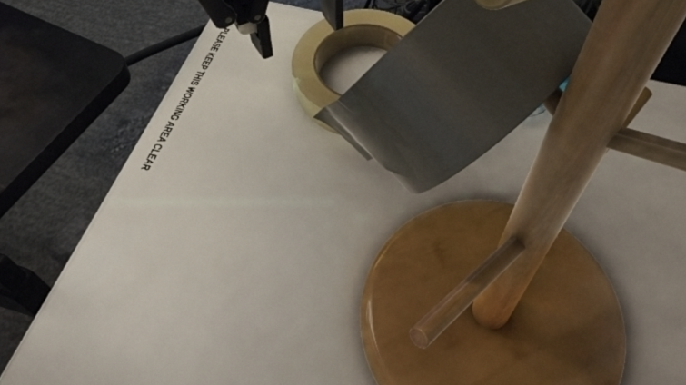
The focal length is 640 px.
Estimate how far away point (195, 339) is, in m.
0.399
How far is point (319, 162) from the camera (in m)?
0.477
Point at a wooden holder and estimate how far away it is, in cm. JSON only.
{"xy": [460, 326], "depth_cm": 39.2}
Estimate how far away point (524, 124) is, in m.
0.500
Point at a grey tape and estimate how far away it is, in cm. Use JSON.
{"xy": [485, 62], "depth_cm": 21.6}
